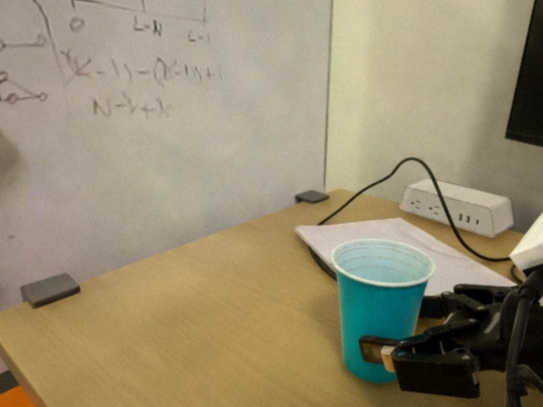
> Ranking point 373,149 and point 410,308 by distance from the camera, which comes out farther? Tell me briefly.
Probably point 373,149.
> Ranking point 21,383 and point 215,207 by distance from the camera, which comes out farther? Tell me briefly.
Probably point 215,207.
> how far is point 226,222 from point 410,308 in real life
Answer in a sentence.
The distance is about 49.7 centimetres.
